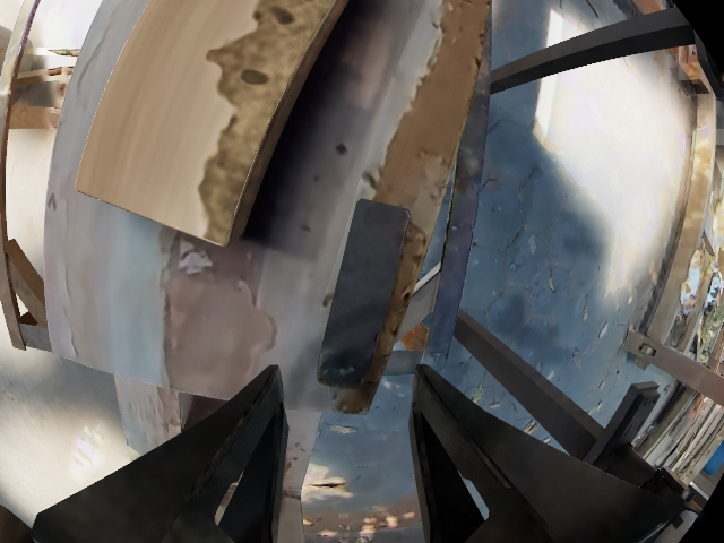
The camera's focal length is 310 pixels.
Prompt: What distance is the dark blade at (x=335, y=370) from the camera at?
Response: about 136 millimeters

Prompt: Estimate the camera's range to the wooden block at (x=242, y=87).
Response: about 71 millimeters

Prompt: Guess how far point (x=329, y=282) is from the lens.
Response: about 126 millimeters

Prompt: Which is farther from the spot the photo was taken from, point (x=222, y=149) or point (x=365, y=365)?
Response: point (x=365, y=365)

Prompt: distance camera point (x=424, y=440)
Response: about 81 millimeters

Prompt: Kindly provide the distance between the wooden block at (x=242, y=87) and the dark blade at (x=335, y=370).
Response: about 116 millimeters

